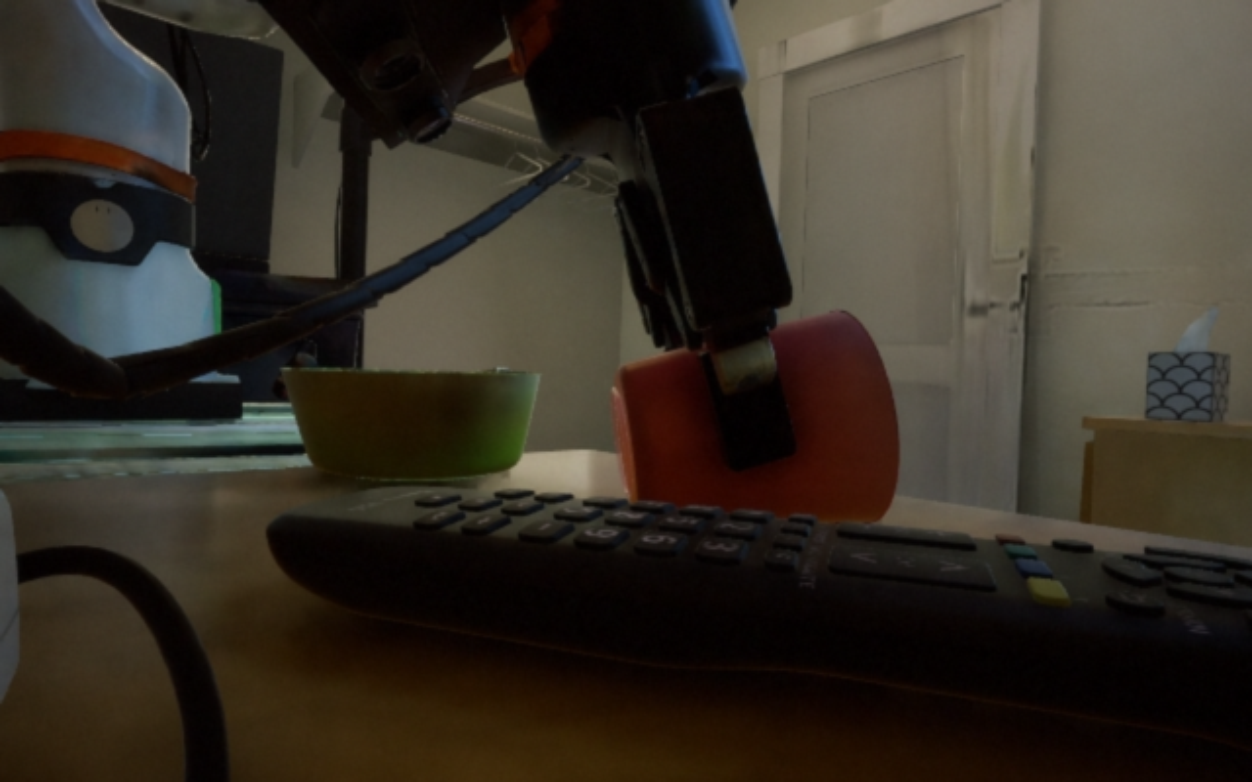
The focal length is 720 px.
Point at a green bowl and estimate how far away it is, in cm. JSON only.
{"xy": [431, 415], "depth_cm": 29.7}
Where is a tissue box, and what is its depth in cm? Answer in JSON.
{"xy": [1174, 374], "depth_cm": 134.9}
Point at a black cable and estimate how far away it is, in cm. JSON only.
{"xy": [198, 761], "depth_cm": 7.5}
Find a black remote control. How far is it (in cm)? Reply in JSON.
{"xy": [705, 577], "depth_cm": 11.1}
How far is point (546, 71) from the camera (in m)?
0.227
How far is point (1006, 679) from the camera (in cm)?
9.8
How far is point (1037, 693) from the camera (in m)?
0.097
